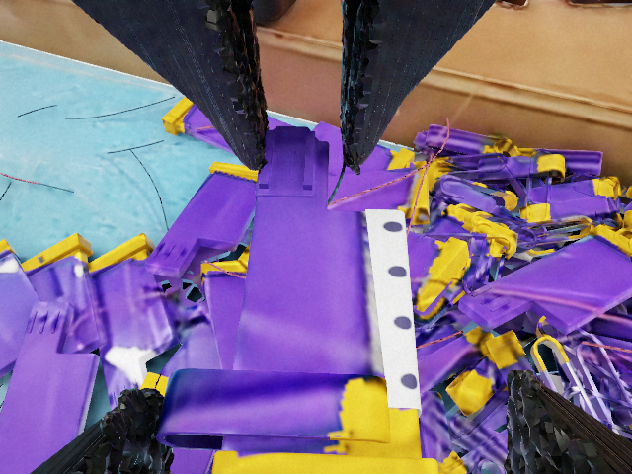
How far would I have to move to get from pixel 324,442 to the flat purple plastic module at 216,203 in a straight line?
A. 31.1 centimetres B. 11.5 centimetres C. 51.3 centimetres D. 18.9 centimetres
D. 18.9 centimetres
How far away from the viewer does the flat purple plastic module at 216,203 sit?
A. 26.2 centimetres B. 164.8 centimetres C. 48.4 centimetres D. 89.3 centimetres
A. 26.2 centimetres
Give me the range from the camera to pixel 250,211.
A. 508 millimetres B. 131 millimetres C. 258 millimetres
C. 258 millimetres
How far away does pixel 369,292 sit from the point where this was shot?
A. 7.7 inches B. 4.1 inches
B. 4.1 inches
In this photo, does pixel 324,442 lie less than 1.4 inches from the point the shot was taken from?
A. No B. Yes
A. No
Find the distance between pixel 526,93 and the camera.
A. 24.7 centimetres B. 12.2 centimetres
A. 24.7 centimetres
